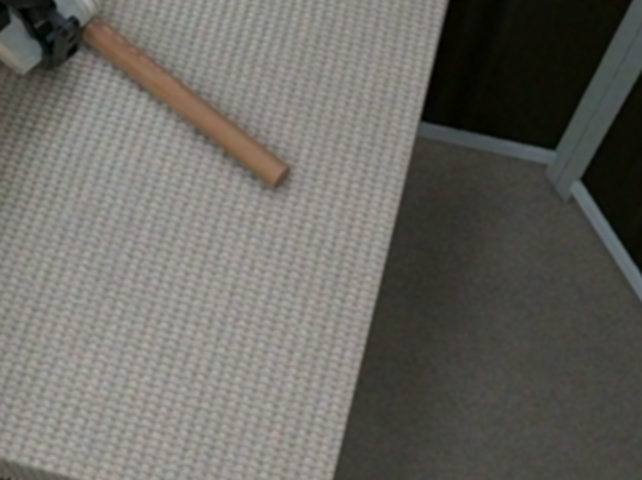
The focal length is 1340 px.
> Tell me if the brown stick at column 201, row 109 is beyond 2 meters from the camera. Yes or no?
No
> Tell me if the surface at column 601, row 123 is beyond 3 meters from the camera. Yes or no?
No
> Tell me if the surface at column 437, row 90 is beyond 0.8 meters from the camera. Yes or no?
Yes
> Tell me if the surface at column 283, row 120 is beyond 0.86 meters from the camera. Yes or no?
Yes
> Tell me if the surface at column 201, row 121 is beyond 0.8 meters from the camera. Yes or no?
Yes
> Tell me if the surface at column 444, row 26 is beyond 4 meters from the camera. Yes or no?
No
